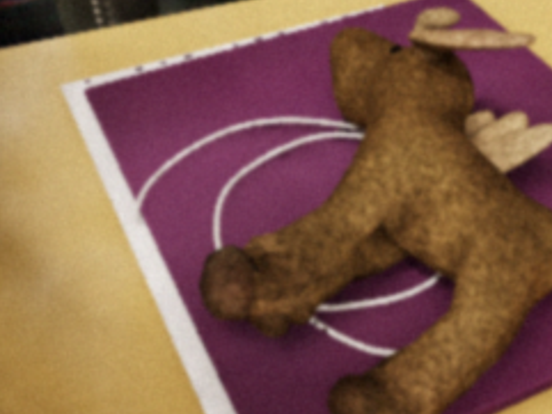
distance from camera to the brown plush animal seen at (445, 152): 15 inches
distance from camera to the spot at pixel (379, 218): 14 inches
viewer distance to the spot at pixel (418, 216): 14 inches
